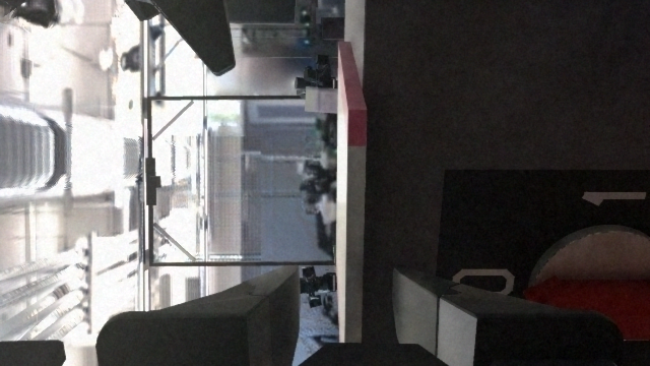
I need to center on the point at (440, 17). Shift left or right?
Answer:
Right, as far as I can tell.
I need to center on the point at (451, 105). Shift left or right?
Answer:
Right, as far as I can tell.
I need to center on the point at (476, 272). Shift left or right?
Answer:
Right, as far as I can tell.
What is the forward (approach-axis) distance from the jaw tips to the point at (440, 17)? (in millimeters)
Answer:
It's 18 millimeters.
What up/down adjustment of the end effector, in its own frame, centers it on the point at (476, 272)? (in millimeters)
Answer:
Move the gripper 13 millimeters down.
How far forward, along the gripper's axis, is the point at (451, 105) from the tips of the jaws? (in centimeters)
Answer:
Close to 2.1 centimeters.
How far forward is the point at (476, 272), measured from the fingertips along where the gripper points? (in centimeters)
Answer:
Approximately 2.7 centimeters.
